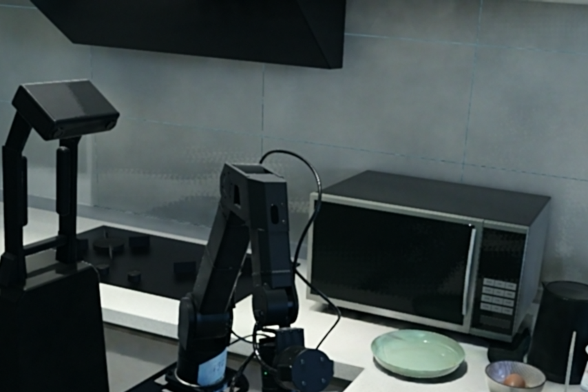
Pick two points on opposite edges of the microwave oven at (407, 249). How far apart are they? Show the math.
Physical size ≈ 56.2 cm
Edge pixels: (308, 235), (540, 270)
Size in pixels = sqrt((540 - 308)^2 + (270 - 235)^2) = 235 px
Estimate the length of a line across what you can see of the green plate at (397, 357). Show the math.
Physical size ≈ 19.6 cm
Edge pixels: (373, 353), (465, 353)
Size in pixels = 465 - 373 = 92 px
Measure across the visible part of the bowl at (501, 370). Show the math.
Physical size ≈ 10.7 cm
Edge pixels: (486, 384), (544, 384)
Size in pixels = 544 - 486 = 58 px
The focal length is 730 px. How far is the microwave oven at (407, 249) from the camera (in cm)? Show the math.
Distance = focal length * physical size / size in pixels = 730 * 56.2 / 235 = 174.6 cm
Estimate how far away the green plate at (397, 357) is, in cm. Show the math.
Distance = focal length * physical size / size in pixels = 730 * 19.6 / 92 = 155.5 cm
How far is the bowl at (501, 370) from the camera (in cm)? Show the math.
Distance = focal length * physical size / size in pixels = 730 * 10.7 / 58 = 134.7 cm
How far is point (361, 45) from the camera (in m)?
1.94
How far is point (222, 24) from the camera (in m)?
1.85
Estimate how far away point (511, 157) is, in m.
1.89
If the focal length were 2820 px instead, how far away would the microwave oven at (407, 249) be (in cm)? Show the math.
Distance = focal length * physical size / size in pixels = 2820 * 56.2 / 235 = 674.4 cm
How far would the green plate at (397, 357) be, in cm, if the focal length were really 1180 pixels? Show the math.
Distance = focal length * physical size / size in pixels = 1180 * 19.6 / 92 = 251.4 cm
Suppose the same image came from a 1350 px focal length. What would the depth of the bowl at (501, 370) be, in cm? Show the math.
Distance = focal length * physical size / size in pixels = 1350 * 10.7 / 58 = 249.1 cm
